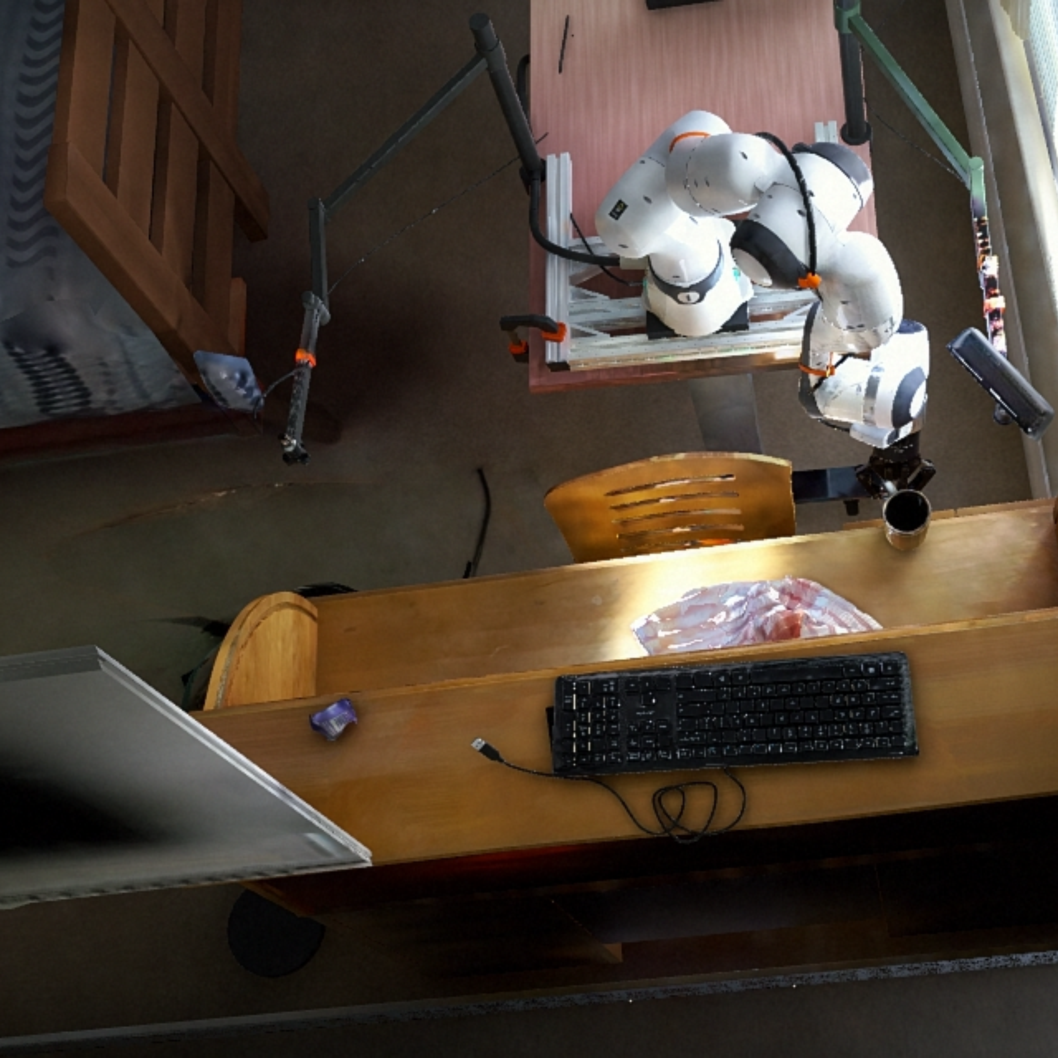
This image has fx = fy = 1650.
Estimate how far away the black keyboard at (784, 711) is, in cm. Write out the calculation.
True size ~ 45.3 cm
Edge pixels: (547, 726), (912, 703)
Apparent size = sqrt((912 - 547)**2 + (726 - 703)**2) = 366 px
Distance from the camera = focal length * true size / apparent size = 1650 * 45.3 / 366 = 204.2 cm
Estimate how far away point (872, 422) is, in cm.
246.3
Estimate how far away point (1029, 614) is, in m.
2.10
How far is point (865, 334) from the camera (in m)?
2.24
